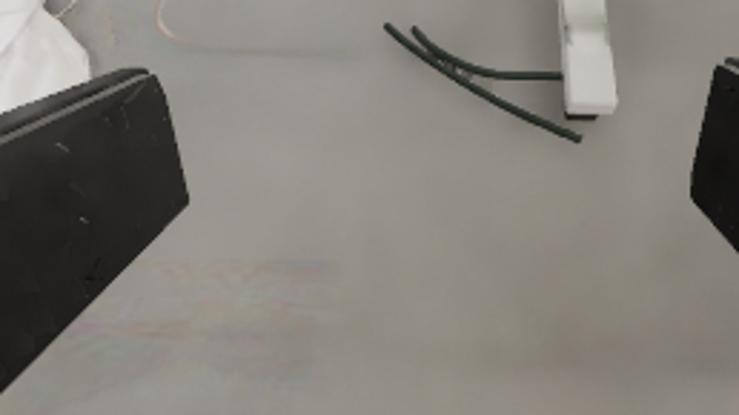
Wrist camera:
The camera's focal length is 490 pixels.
Q1. From this vantage point, how far off is the surface at x=588, y=293?
[A] 110.5 cm
[B] 217.4 cm
[C] 28.6 cm
[D] 56.2 cm
A1. [D]

Q2. how far is the surface at x=207, y=198 from the surface at x=471, y=327 in real life
[A] 8.9 cm
[B] 18.3 cm
[C] 78.6 cm
[D] 38.0 cm
A2. [D]

Q3. The surface at x=734, y=390 and the surface at x=207, y=198: which is further from the camera?
[A] the surface at x=734, y=390
[B] the surface at x=207, y=198
A3. [B]

Q4. Now find how far the surface at x=379, y=350 is from the surface at x=588, y=293.
[A] 142.7 cm
[B] 80.0 cm
[C] 25.2 cm
[D] 44.9 cm
A4. [C]

Q5. Find which of the surface at x=425, y=130 and the surface at x=471, y=327 lies farther from the camera.
[A] the surface at x=471, y=327
[B] the surface at x=425, y=130
A5. [B]

Q6. Estimate the distance between the camera and the surface at x=21, y=382.
[A] 117.5 cm
[B] 66.9 cm
A6. [B]

